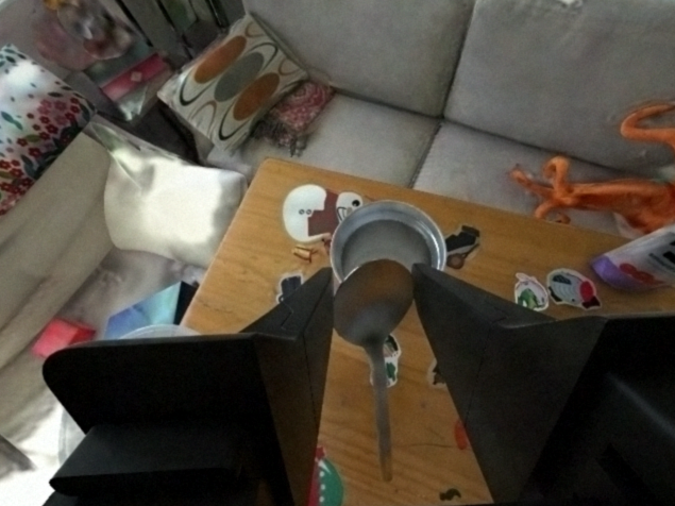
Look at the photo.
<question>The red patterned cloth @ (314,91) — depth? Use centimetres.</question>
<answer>around 119.4 cm</answer>
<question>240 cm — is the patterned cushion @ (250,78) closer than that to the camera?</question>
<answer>yep</answer>
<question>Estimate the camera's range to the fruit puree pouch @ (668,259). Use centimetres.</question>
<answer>around 25.0 cm</answer>
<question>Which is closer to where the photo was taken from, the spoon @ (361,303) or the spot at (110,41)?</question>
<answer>the spoon @ (361,303)</answer>
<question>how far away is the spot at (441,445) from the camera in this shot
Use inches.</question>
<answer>around 10.6 in</answer>
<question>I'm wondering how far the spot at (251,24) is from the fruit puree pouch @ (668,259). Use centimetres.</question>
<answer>around 137.8 cm</answer>
